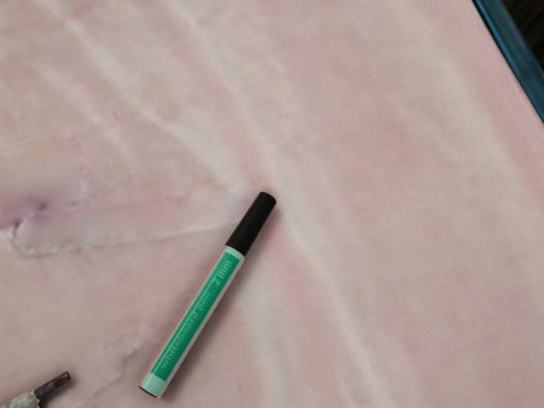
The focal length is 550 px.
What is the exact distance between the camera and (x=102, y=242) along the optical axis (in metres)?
0.358

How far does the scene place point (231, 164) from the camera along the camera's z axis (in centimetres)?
38.4

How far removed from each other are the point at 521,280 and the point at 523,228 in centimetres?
3.7

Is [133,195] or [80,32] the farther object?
[80,32]

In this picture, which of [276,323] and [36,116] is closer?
[276,323]

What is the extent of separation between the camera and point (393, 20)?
43.2 centimetres

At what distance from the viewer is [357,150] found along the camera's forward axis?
1.303 feet

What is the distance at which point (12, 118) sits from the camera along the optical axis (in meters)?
0.378

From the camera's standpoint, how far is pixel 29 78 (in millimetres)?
388

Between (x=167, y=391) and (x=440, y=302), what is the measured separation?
18.8cm

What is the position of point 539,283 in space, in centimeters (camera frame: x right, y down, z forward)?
(18.5, 5.5, 37.7)

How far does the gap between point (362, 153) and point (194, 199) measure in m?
0.126

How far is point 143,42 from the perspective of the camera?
40.6cm

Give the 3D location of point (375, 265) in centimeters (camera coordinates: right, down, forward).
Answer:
(7.0, 4.2, 37.2)

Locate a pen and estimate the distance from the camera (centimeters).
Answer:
(19,402), 31.5 centimeters

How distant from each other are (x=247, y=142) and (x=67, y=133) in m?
0.125

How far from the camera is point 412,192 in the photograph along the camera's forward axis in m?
0.392

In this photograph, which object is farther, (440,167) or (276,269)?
(440,167)
